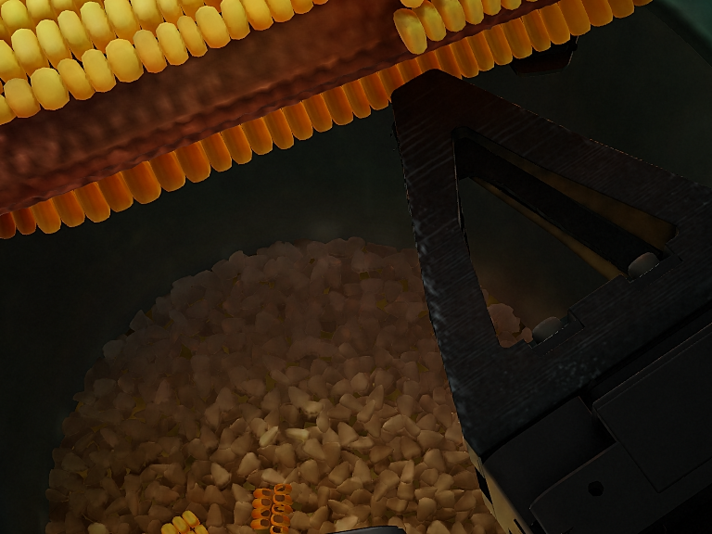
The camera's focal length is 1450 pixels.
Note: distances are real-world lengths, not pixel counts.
As the crow flies, point (12, 336) to point (594, 101) is 0.23 metres.
As the crow flies, point (75, 297) to point (22, 244) is 0.06 metres.
As the crow flies, point (122, 181) to point (293, 460) is 0.31 metres.
